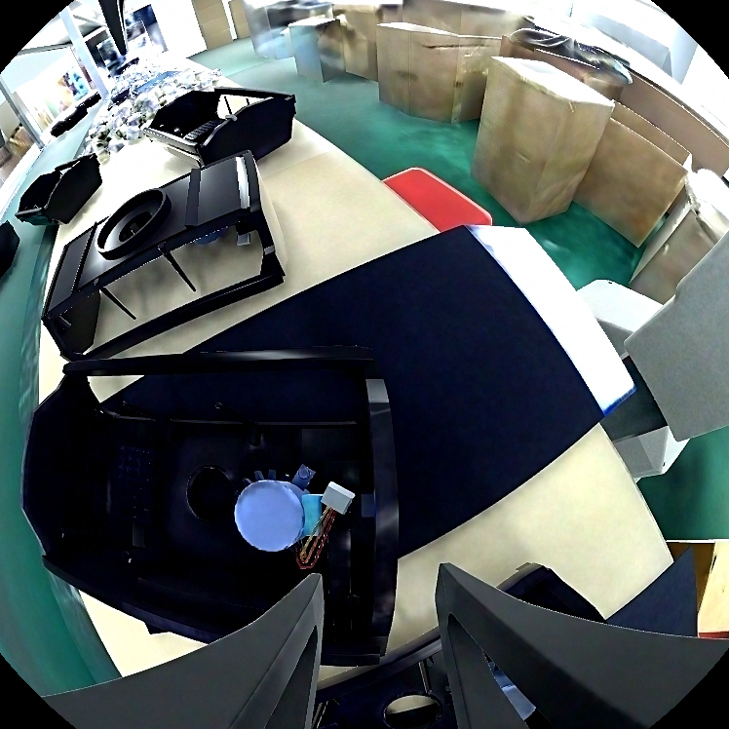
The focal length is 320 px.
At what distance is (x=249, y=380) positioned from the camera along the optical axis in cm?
18.0

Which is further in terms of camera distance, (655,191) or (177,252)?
(655,191)

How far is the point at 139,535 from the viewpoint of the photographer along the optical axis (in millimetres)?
133

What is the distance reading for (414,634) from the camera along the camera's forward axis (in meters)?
0.123

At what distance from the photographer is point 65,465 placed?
119 millimetres

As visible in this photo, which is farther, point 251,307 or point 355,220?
point 355,220

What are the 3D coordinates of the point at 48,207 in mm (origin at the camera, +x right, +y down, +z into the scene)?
(-416, -207, 234)

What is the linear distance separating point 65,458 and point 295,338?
16.2cm

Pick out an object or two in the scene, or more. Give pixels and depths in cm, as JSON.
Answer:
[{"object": "black fan housing", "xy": [153, 551], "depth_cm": 11.6}]

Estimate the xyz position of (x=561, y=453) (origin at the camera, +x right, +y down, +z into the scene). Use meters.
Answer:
(0.111, 0.050, 0.152)

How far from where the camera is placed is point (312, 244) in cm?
22.0

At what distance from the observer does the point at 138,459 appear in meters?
0.140

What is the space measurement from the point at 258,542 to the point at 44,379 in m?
0.284

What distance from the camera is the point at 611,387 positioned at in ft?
0.553

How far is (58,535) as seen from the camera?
0.101 metres

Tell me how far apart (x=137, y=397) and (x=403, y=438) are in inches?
6.96

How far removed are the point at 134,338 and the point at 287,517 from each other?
15.8 cm

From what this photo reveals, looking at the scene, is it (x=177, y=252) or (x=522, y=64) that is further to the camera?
(x=522, y=64)
